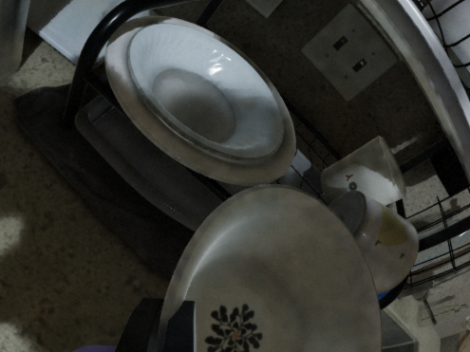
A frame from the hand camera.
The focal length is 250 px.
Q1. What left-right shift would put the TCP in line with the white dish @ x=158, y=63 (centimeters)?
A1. Roughly 3.8 cm left.

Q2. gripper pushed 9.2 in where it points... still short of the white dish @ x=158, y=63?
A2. no

